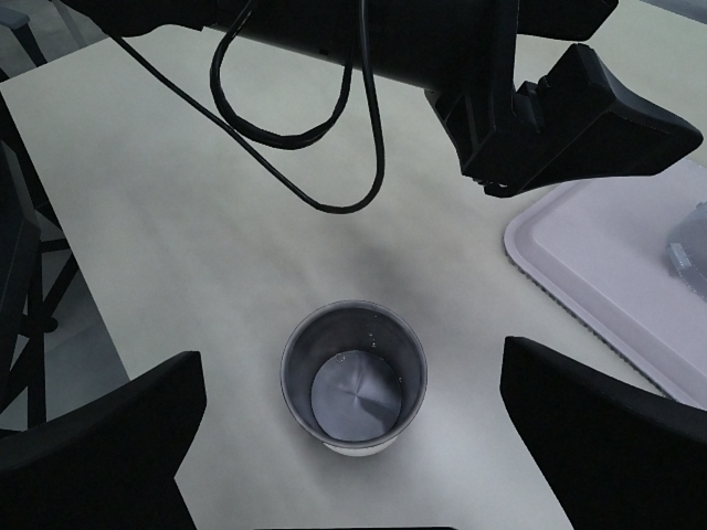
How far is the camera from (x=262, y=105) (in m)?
0.40

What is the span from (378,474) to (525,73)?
420mm

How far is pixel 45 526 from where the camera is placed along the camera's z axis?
0.06 m

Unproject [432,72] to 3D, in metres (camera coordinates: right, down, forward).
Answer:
(0.033, -0.081, 0.155)

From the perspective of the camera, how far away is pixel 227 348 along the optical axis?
260 mm

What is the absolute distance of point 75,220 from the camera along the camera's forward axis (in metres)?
0.32

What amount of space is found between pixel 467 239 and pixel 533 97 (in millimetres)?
179

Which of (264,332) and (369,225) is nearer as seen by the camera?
(264,332)

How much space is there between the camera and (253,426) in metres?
0.23

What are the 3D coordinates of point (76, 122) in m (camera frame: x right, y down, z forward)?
(-0.313, -0.161, 0.394)

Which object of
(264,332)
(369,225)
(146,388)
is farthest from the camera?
(369,225)

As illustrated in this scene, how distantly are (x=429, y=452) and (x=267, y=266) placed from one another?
6.93 inches

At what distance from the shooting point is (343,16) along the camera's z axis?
0.14 meters

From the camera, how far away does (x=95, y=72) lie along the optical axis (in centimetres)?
44.1

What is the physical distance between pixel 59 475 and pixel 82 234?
32.7cm

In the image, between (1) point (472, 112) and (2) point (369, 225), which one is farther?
(2) point (369, 225)

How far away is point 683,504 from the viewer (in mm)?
59
